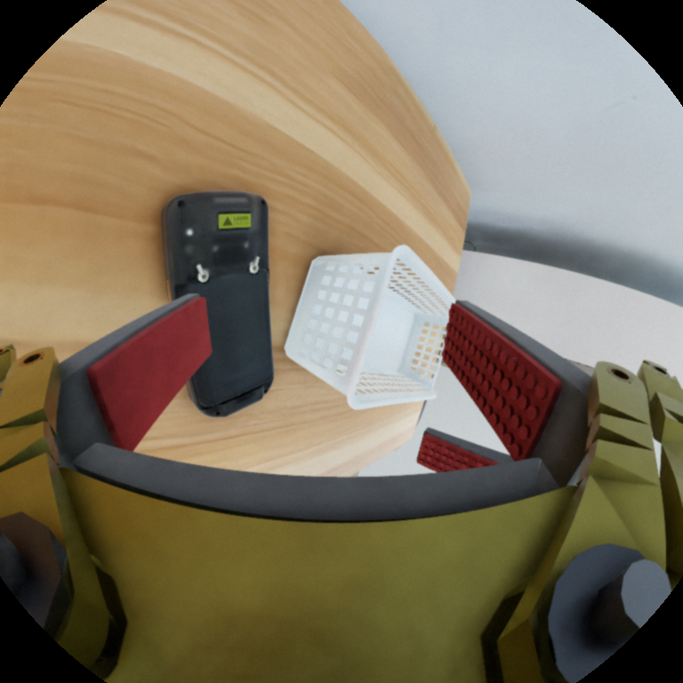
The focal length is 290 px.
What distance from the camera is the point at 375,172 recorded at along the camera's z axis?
280 mm

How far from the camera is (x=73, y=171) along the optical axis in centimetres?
8.5

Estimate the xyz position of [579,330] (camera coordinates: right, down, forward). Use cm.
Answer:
(53.7, -2.5, 48.8)

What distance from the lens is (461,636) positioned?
10 mm

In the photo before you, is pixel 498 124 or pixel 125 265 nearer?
pixel 125 265

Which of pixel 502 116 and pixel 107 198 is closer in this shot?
pixel 107 198

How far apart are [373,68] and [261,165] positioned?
0.707 feet

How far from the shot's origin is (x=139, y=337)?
54mm

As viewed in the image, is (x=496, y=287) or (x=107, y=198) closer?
(x=107, y=198)

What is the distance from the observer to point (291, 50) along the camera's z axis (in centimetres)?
14.9

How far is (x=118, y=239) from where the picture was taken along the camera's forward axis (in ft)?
0.398

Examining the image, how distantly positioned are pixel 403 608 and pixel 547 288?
721 millimetres

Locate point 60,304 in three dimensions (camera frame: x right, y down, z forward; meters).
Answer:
(-0.155, -0.020, 0.102)

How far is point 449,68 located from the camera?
0.224 m

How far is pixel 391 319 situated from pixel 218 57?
35.6cm

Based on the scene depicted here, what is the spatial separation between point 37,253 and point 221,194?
0.374 feet

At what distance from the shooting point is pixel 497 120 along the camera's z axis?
0.293 meters
